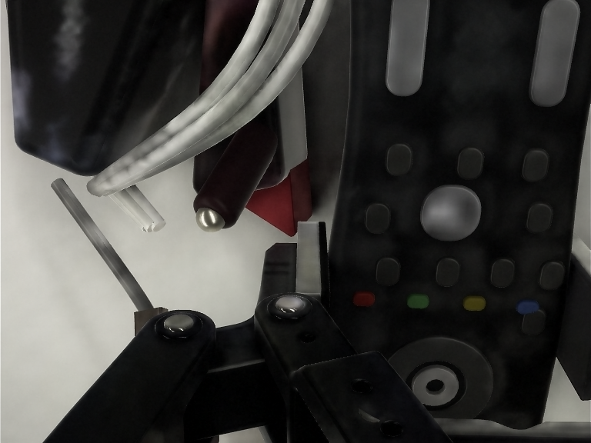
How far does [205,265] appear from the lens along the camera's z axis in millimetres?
202

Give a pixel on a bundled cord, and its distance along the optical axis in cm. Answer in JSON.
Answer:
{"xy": [82, 104], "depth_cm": 14.8}

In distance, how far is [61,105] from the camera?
150 mm

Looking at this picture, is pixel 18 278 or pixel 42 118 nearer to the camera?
pixel 42 118

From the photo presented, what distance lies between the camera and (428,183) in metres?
0.13

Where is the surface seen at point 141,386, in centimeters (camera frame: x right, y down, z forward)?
(-2.2, 2.4, 10.0)

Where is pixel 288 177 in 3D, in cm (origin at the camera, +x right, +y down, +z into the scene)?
(-0.2, -1.1, 16.8)

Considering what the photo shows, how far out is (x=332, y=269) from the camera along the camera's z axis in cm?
14.1

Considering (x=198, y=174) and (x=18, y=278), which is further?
(x=18, y=278)

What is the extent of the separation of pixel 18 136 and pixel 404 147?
85 millimetres

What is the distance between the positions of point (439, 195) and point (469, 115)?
1.6 centimetres

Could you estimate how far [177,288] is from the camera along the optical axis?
0.21 m

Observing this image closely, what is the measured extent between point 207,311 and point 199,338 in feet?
0.31

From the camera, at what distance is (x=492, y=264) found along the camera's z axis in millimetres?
139

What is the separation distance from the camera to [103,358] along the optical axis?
21.7 centimetres

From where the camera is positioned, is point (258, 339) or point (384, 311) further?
point (384, 311)

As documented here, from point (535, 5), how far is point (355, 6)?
0.101ft

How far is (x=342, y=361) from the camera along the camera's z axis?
9.8 cm
